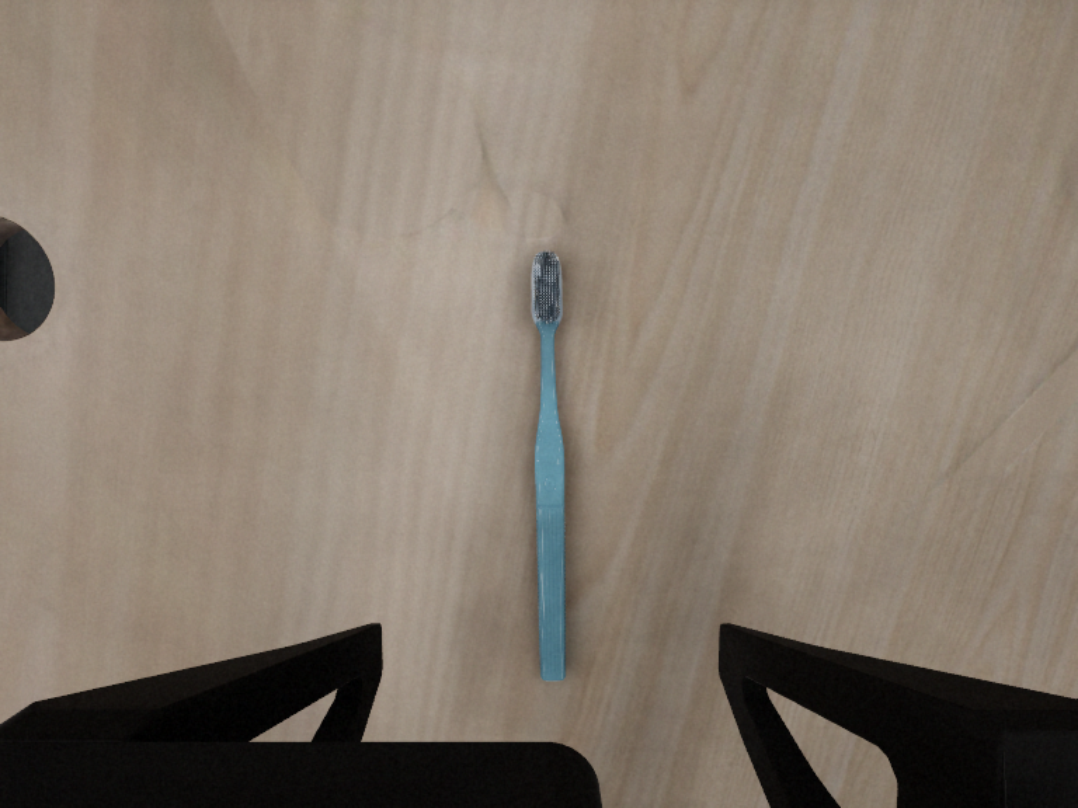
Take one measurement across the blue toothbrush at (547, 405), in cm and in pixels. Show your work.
Physical size ~ 18.2 cm
Edges: (546, 251), (551, 681)
Size in pixels = sqrt((551 - 546)**2 + (681 - 251)**2) = 430 px
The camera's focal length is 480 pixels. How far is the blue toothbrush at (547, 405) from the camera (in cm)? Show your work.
Depth = focal length * physical size / size in pixels = 480 * 18.2 / 430 = 20.3 cm
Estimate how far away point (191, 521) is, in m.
0.212
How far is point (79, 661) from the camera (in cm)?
22.2
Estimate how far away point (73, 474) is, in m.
0.209
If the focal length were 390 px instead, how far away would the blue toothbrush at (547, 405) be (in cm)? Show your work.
Depth = focal length * physical size / size in pixels = 390 * 18.2 / 430 = 16.5 cm
